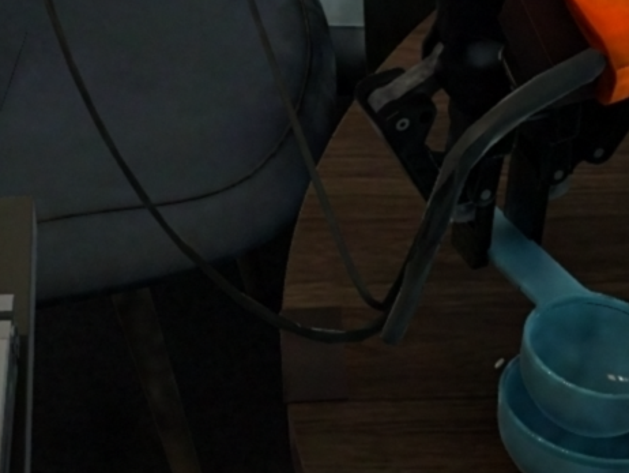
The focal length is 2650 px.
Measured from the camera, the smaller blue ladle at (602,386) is 1.05 m away.
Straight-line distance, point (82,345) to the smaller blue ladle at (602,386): 1.69 m.
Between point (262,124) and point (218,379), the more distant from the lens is point (218,379).
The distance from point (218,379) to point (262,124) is 0.45 m.
